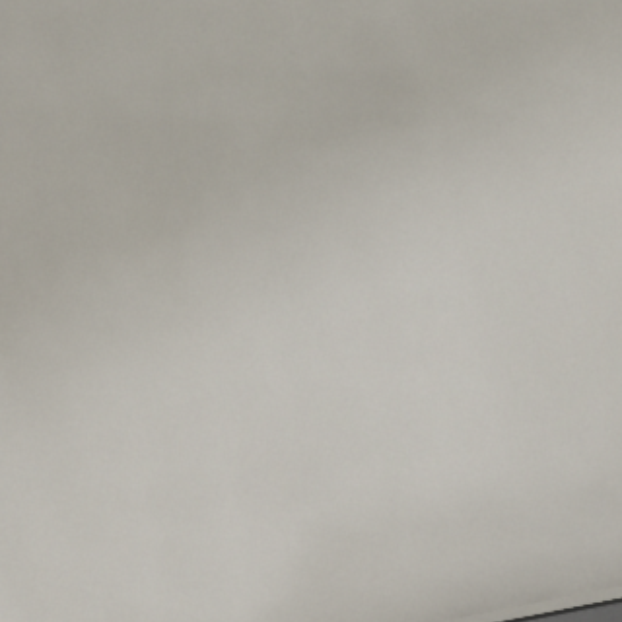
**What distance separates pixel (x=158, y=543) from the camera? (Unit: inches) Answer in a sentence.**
From where the picture was taken, pixel (x=158, y=543) is about 39.0 in away.

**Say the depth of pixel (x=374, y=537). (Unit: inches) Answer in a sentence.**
From the look of it, pixel (x=374, y=537) is 38.6 in from the camera.

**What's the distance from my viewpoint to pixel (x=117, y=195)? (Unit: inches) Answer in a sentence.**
The range from the camera to pixel (x=117, y=195) is 40.5 in.

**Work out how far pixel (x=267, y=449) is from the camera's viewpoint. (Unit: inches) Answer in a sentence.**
Pixel (x=267, y=449) is at a depth of 39.1 in.

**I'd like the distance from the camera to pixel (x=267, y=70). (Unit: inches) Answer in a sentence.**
Pixel (x=267, y=70) has a depth from the camera of 40.7 in.

